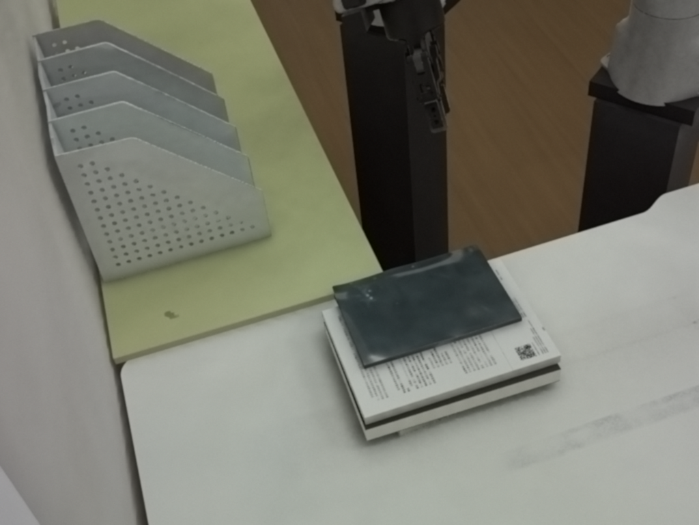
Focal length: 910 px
### Distance of the thin book at pixel [465, 299] from the lens, in cm?
118 cm

### Please report the distance between the lens and the surface at [93, 336]. I need it in cm.
116 cm

### From this vantage point, how far off is the desk file rack at pixel [123, 152], in cm?
119 cm

### Out of the white book at pixel [425, 382] and the surface at [675, 128], which is closer in?
the white book at pixel [425, 382]

### Is the surface at [151, 24] farther from the camera than the surface at [355, 227], or is it the other way around?
the surface at [151, 24]

